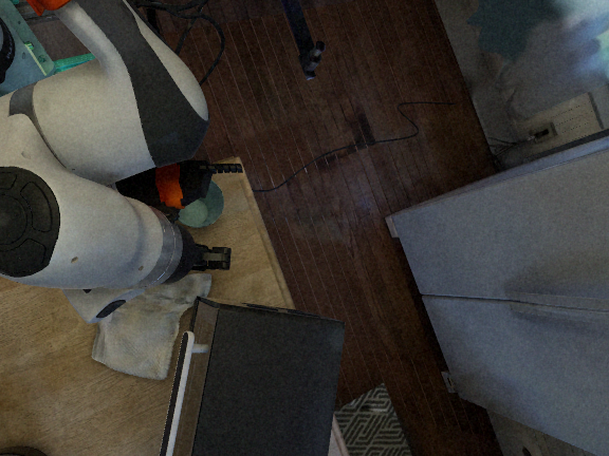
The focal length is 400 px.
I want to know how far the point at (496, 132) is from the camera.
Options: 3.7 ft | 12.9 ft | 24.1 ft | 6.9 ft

6.9 ft

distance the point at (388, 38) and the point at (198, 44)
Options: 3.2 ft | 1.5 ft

3.2 ft

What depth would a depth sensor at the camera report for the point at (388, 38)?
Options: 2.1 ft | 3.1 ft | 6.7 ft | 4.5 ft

6.7 ft

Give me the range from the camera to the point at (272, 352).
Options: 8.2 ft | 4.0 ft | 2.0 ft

2.0 ft

